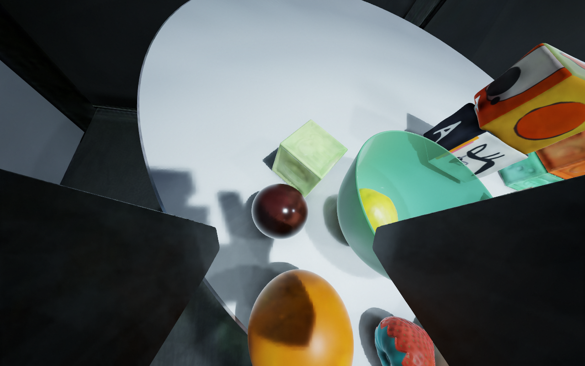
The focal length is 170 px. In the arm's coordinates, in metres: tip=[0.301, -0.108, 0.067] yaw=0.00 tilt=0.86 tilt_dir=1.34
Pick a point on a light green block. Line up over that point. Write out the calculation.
Light green block: pixel (303, 173)
Spot straight below the gripper: (265, 254)
Offset right in the picture ≈ 0.030 m
Offset up in the picture ≈ 0.076 m
Picture right, in the arm's axes = (cos(yaw), sin(yaw)) = (cos(0.00), sin(0.00)) = (1.000, 0.000)
Picture up, in the arm's axes = (-sin(yaw), cos(yaw)) = (0.000, 1.000)
Move = offset right × picture right + offset up × picture up = 0.030 × (1.000, 0.000) + 0.076 × (0.000, 1.000) = (0.030, 0.076) m
Goal = tip + move = (0.301, -0.108) + (0.030, 0.076) = (0.331, -0.032) m
Length of the move = √(0.030² + 0.076²) = 0.082 m
Lined up before the move (within 0.02 m)? 0.082 ≥ 0.02, so no
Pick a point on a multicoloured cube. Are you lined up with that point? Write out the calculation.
Multicoloured cube: pixel (534, 110)
Spot straight below the gripper: (265, 254)
Offset right in the picture ≈ 0.273 m
Offset up in the picture ≈ 0.146 m
Picture right, in the arm's axes = (cos(yaw), sin(yaw)) = (cos(0.00), sin(0.00)) = (1.000, 0.000)
Picture up, in the arm's axes = (-sin(yaw), cos(yaw)) = (0.000, 1.000)
Move = offset right × picture right + offset up × picture up = 0.273 × (1.000, 0.000) + 0.146 × (0.000, 1.000) = (0.273, 0.146) m
Goal = tip + move = (0.301, -0.108) + (0.273, 0.146) = (0.574, 0.038) m
Length of the move = √(0.273² + 0.146²) = 0.310 m
Lined up (within 0.02 m)? 0.310 ≥ 0.02, so no
